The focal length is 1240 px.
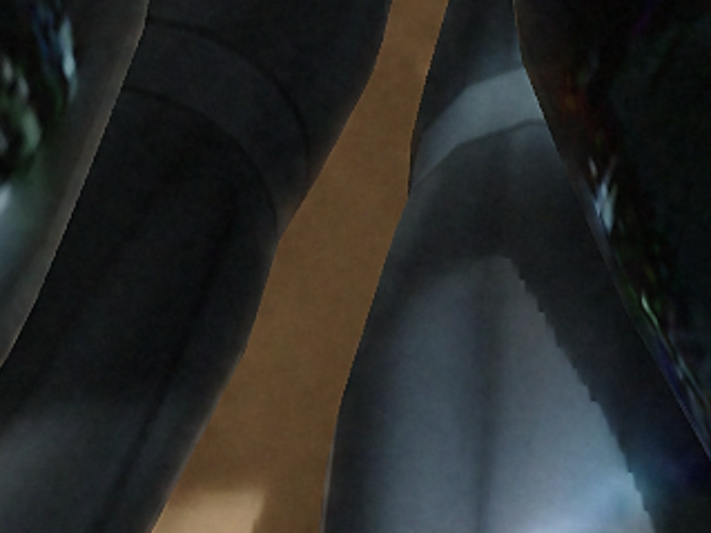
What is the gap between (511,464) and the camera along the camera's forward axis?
127 mm

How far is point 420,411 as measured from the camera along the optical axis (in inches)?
5.41

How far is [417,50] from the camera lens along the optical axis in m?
0.282

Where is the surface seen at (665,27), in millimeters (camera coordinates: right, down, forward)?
(33, -26, 131)

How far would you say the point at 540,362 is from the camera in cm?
13.6

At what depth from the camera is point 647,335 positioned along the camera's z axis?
0.439ft

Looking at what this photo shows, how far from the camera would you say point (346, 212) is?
233 mm

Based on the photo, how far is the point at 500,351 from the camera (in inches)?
5.41

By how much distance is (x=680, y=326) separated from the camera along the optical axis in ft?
0.405

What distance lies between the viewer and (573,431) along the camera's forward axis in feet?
0.423

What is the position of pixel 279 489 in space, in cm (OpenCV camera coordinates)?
(-1.1, 3.3, 18.3)

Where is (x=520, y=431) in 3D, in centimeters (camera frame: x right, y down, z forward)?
(1.7, 1.7, 12.9)
